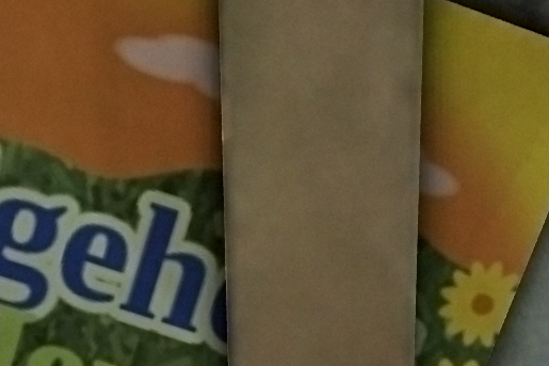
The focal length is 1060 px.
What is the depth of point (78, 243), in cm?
15.1
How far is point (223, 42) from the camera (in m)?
0.128
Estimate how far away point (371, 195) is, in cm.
13.3
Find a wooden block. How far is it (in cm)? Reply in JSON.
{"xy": [357, 42], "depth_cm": 12.8}
